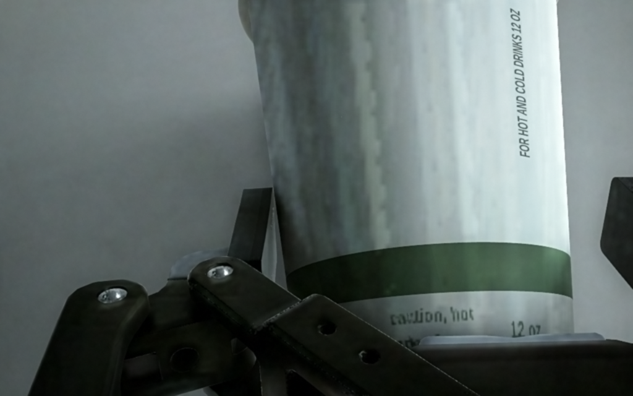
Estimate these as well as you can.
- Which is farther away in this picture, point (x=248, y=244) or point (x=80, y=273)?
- point (x=80, y=273)
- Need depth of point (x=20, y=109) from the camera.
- around 0.216 m
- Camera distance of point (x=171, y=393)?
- around 0.116 m
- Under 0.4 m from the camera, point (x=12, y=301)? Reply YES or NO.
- YES
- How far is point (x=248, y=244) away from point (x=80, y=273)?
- around 0.086 m
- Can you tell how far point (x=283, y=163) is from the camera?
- around 0.146 m
